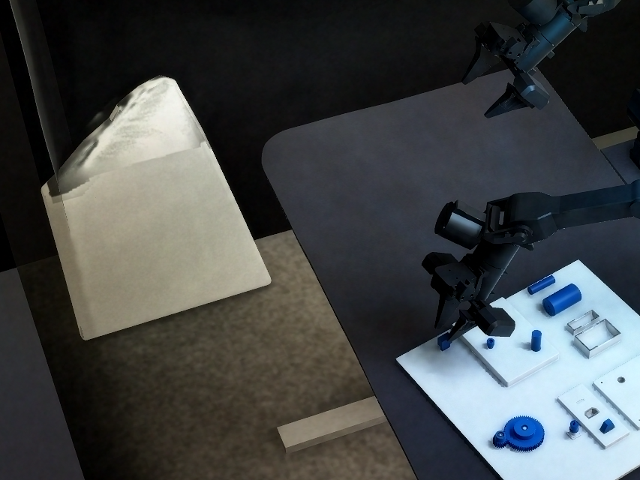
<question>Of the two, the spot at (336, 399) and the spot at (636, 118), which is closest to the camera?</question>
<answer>spot at (636, 118)</answer>
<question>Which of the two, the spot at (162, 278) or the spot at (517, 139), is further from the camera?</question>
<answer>spot at (162, 278)</answer>
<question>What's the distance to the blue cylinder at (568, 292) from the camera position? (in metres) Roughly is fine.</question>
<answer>2.4</answer>
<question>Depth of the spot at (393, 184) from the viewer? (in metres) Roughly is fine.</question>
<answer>2.7</answer>
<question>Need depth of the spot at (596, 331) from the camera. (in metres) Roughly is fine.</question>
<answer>2.4</answer>
